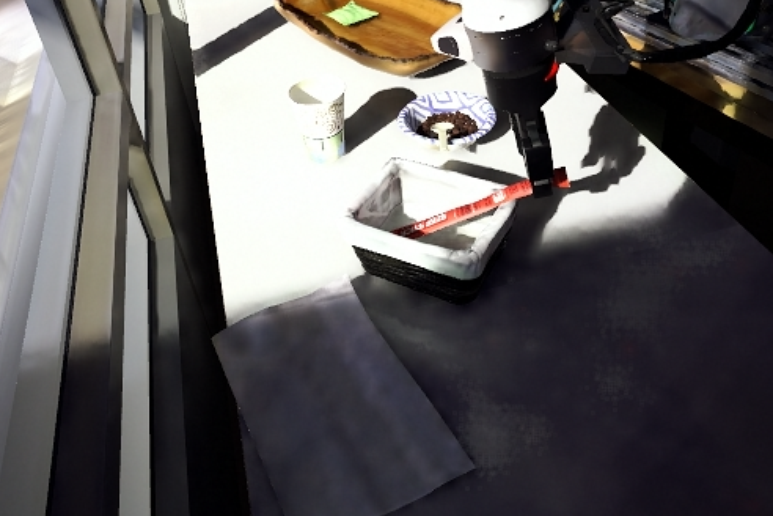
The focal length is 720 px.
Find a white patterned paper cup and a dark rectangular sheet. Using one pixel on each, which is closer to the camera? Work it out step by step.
White patterned paper cup: pixel (324, 131), depth ≈ 107.4 cm
Dark rectangular sheet: pixel (332, 423), depth ≈ 74.0 cm
Depths: 74.0 < 107.4
Answer: dark rectangular sheet
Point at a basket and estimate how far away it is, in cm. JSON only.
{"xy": [420, 276], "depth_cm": 85.1}
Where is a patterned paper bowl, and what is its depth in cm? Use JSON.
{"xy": [487, 112], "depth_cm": 111.0}
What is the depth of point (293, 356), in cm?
81.6
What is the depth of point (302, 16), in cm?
152.8
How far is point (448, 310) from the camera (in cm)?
84.6
